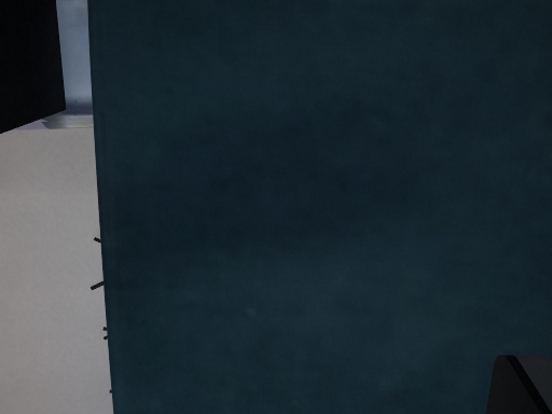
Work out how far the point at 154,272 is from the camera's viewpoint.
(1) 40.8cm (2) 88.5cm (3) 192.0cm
1
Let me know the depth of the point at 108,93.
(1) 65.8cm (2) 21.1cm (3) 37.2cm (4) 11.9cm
3
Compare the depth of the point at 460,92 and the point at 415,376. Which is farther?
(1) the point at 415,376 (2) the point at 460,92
1
